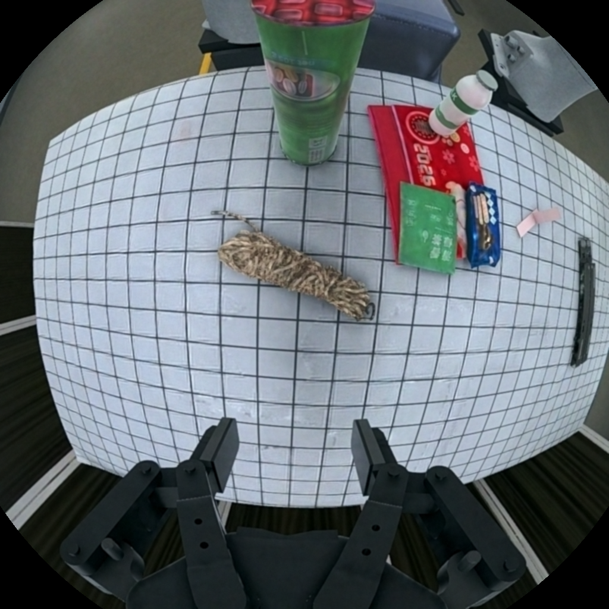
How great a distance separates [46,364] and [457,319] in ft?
2.397

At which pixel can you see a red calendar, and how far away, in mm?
(426, 151), 245 mm

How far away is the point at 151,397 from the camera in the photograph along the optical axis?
30.7 cm

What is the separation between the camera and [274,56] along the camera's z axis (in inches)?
3.70

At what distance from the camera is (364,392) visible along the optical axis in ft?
0.995

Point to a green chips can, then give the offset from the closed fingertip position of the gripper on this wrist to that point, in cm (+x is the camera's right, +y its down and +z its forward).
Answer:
[301,80], offset (0.4, -20.6, -1.0)

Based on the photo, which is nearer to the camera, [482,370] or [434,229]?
[434,229]

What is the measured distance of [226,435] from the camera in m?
0.103

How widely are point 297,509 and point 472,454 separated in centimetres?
69.4

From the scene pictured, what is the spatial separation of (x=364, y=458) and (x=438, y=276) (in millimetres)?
254

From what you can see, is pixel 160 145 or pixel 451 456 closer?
pixel 160 145

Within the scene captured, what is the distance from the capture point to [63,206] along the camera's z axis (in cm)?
26.0

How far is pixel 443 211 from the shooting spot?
25.5 cm

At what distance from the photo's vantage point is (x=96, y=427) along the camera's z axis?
32.2 centimetres

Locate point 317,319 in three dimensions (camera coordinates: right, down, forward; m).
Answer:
(0.015, 0.017, 0.288)

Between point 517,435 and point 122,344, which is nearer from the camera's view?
point 122,344

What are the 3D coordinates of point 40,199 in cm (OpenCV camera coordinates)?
(-50.1, -19.9, 25.4)

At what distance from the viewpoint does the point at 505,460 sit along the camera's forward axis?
1.107 feet

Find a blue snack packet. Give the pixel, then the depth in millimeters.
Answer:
(484, 206), 236 millimeters

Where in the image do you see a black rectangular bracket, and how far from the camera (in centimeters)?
[577, 355], 28.5 centimeters

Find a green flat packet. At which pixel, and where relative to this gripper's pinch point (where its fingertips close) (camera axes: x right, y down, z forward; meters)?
(417, 238), offset (0.134, -0.145, 0.139)

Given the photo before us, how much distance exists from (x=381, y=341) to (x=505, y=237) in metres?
0.241
